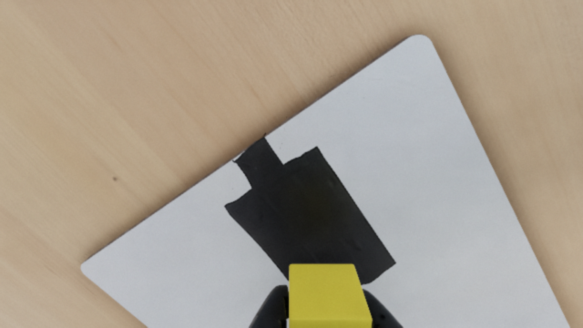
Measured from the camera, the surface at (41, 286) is 0.162 m away.
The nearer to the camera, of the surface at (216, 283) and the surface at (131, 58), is the surface at (131, 58).
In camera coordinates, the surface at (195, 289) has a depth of 0.147 m.
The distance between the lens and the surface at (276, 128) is 0.112 m.
